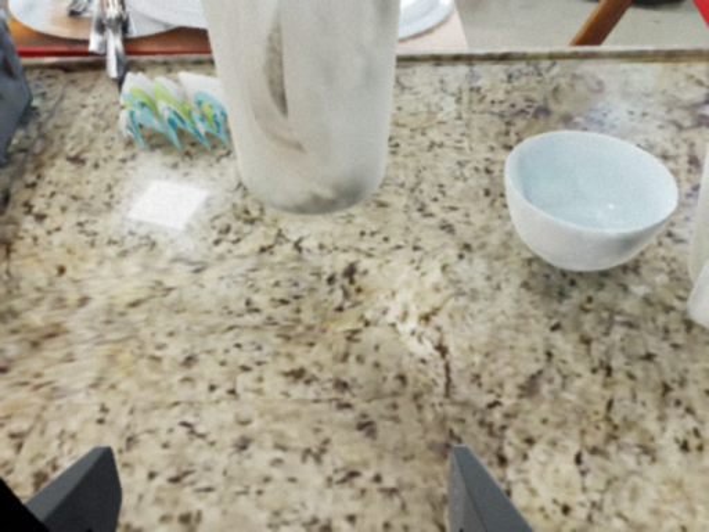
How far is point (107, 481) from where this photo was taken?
131mm

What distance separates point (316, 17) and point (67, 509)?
0.408 m

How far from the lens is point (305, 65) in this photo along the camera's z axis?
1.616ft

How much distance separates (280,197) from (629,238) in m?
0.274

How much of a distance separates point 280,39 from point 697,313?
13.08 inches

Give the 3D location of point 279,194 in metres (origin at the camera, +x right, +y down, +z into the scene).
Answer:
(-0.063, -0.059, 0.589)

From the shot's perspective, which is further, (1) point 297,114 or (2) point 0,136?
(2) point 0,136

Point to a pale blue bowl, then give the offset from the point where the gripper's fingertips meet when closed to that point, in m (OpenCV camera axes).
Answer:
(561, 189), offset (0.187, -0.103, 0.457)

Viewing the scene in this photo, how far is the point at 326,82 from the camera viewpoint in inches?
19.88

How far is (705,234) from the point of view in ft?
1.651

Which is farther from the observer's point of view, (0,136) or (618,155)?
(0,136)

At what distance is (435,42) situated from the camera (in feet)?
2.725

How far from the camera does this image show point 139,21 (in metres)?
0.827

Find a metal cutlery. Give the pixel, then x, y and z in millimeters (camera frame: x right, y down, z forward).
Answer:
(96, 29), at (-291, -266, 800)

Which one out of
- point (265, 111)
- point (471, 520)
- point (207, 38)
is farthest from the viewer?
point (207, 38)

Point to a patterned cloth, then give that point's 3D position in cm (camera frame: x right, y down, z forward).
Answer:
(164,110), at (-17.4, -14.3, 64.9)

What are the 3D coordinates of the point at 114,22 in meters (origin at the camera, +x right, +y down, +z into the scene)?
(-0.273, -0.276, 0.806)

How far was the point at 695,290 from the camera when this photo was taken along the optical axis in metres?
0.474

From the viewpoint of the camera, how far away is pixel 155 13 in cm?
81.5

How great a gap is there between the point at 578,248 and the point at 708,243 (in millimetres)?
92
